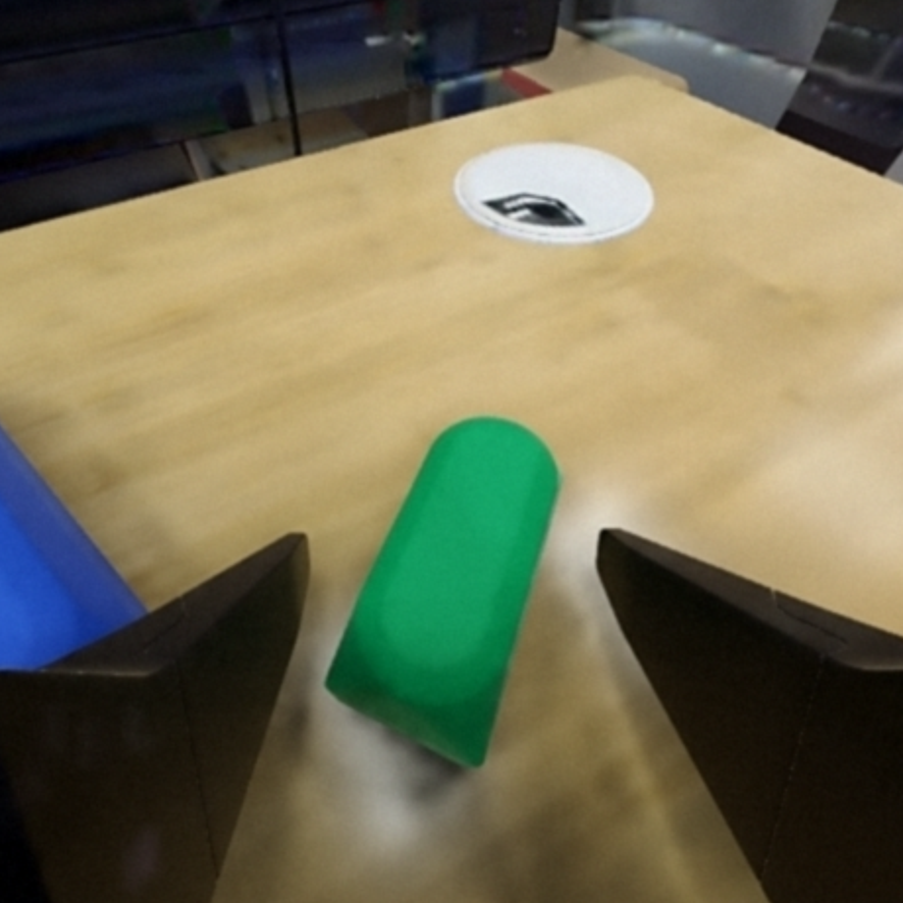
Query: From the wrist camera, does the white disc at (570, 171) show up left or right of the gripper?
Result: Right.
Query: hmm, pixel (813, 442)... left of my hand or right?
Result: Right.
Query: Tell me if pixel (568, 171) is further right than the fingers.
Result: Yes.
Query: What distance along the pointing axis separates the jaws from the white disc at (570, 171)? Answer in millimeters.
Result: 168 millimeters.
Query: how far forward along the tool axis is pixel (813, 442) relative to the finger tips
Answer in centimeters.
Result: 4.0 centimeters.
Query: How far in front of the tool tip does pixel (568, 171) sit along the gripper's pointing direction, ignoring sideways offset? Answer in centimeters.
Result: 16.8 centimeters.
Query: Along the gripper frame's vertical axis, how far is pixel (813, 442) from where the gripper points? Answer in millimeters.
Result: 14 millimeters up.
